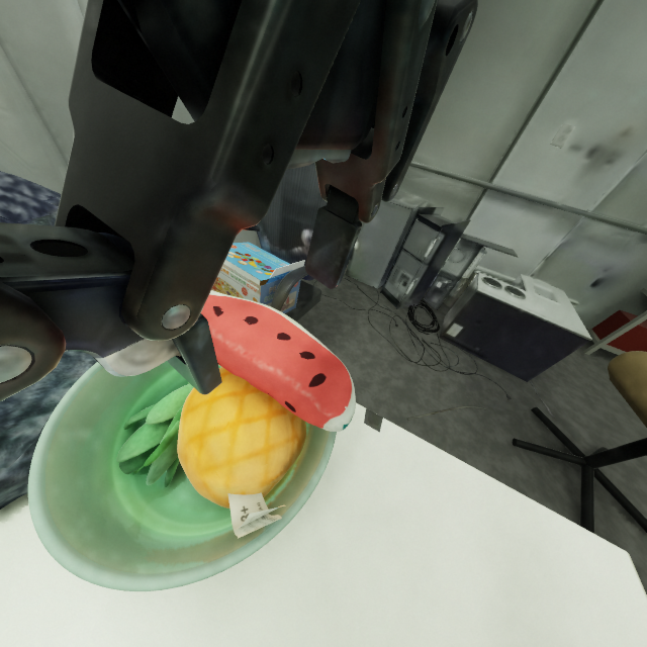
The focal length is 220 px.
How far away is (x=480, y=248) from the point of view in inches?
59.19

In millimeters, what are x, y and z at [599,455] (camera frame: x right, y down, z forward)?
(1234, 589, 984)

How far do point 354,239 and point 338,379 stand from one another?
0.249ft

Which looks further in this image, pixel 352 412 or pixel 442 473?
pixel 442 473

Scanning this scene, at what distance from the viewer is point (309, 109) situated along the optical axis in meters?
0.033

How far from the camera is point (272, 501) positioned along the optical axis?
13.3cm

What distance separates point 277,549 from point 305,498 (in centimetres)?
9.0

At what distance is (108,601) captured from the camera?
13.3 centimetres

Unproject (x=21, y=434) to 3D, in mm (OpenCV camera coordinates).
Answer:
(-204, 75, 149)

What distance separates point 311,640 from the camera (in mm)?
137

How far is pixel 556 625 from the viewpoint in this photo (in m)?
0.163

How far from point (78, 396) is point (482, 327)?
5.753ft

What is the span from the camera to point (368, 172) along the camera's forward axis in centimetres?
7.4

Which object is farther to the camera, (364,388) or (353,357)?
(353,357)

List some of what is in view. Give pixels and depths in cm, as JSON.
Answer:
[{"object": "toy watermelon slice", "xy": [304, 376], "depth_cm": 12.5}, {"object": "toy pineapple", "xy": [213, 448], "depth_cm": 12.8}, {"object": "upright grey cabinet", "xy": [416, 265], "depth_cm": 153.6}]

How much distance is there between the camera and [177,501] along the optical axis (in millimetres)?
154

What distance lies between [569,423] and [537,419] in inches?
8.57

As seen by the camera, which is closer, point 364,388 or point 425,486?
point 425,486
